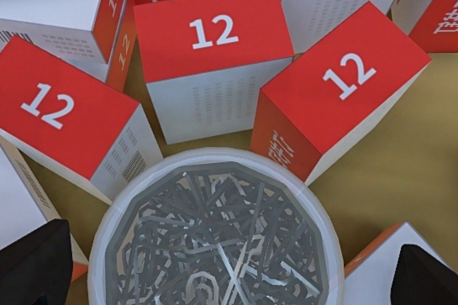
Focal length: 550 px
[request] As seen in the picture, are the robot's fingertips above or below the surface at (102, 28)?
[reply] below
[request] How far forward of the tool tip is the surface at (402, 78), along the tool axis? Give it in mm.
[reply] 30 millimeters
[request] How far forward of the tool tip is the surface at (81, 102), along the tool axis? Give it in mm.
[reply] 22 millimeters
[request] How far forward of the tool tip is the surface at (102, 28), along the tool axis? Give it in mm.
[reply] 56 millimeters
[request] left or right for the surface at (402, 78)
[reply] right
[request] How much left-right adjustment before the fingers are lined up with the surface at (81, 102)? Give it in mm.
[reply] left by 35 millimeters
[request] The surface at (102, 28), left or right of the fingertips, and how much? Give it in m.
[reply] left by 0.04 meters
